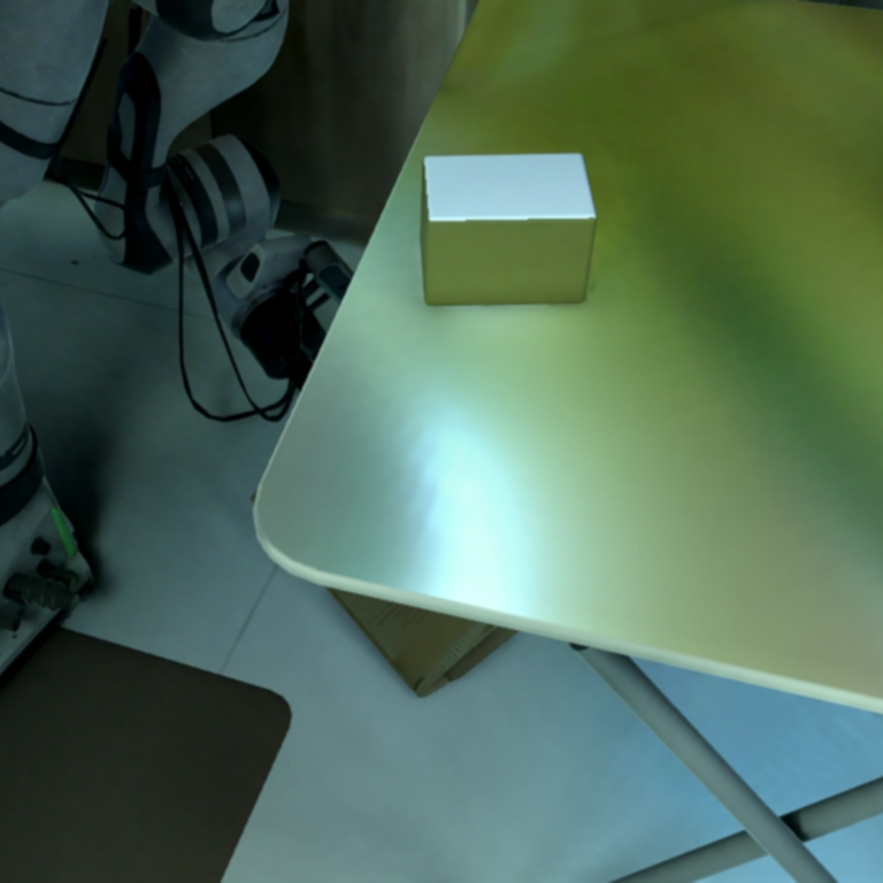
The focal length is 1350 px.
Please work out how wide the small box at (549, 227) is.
105 mm.
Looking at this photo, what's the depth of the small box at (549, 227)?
791 mm.
